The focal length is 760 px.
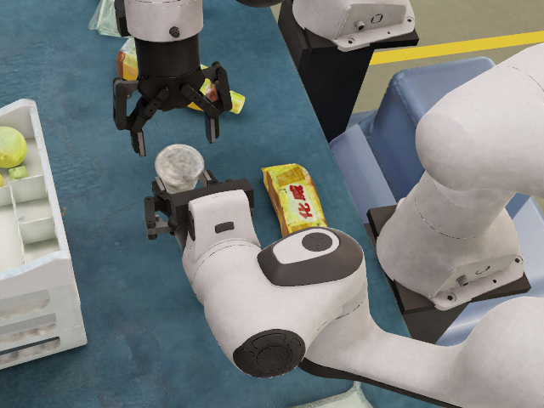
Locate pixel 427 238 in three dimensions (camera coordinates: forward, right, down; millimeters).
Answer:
(1015, 206, 46)

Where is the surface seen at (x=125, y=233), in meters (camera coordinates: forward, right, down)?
(1.096, -0.211, 0.042)

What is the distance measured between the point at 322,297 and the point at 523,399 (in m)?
0.211

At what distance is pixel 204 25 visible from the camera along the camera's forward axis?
133.4 centimetres

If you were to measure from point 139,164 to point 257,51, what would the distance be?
313mm

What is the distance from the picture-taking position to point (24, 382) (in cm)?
96.4

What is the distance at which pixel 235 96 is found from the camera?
1199 mm

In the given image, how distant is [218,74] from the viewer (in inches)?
36.83

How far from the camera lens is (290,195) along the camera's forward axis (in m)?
1.118

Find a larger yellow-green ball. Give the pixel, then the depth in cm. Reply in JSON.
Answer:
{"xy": [1, 150], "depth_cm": 87.3}

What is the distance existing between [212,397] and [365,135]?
646mm

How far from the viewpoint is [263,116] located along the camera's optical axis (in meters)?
1.245

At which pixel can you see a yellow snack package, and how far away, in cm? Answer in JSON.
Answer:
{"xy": [283, 183], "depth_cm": 112.9}

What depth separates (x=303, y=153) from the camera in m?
1.217

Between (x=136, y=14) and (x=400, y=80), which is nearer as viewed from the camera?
(x=136, y=14)

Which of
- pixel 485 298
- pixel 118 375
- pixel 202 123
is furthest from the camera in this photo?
pixel 202 123

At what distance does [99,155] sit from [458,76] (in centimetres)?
62.1

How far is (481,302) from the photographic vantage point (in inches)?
59.95

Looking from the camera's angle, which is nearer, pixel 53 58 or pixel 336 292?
pixel 336 292
